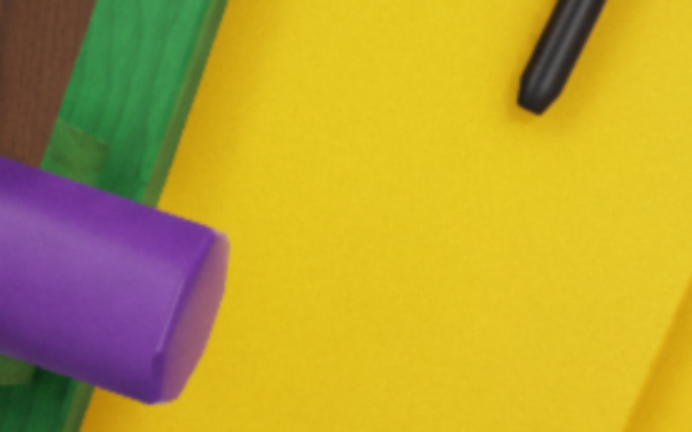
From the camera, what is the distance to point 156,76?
1.019 feet

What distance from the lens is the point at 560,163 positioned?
31.4 cm

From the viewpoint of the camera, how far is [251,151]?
322 mm

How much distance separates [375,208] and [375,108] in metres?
0.018

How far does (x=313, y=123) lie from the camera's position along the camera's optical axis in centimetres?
32.1

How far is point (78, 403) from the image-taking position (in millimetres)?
313

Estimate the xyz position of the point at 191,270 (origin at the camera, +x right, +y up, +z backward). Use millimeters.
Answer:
(-15, -5, -174)

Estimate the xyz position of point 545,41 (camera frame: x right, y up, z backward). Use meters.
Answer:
(0.035, 0.031, -0.309)

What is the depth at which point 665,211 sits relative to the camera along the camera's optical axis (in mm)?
311

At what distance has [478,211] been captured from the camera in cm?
31.5

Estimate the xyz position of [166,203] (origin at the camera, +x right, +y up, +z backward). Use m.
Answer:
(-0.033, 0.002, -0.323)

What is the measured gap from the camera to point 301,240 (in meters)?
0.319

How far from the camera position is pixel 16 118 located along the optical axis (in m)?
0.224
